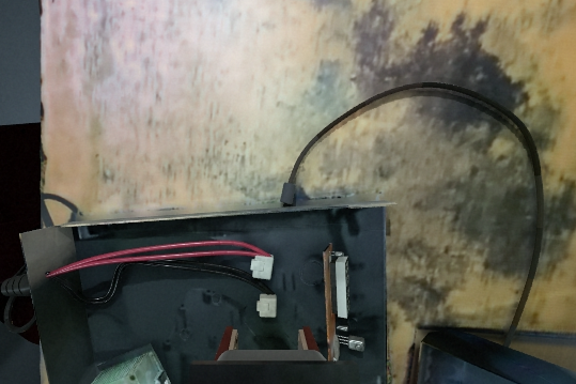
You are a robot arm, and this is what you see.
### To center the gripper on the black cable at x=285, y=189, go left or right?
right

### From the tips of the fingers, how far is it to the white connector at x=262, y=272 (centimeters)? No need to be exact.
about 5 cm

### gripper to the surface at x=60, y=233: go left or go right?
left

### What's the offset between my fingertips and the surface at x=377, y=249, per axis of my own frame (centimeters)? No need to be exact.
right 8 cm, up 4 cm and forward 5 cm

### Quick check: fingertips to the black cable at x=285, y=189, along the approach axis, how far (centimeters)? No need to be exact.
about 5 cm

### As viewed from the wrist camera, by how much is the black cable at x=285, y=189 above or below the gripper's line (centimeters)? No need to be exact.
up 8 cm

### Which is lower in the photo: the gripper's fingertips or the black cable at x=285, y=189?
the gripper's fingertips

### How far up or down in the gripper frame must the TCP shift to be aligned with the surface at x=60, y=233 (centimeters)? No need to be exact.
up 5 cm

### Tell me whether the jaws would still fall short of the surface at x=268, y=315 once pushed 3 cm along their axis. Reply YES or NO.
YES

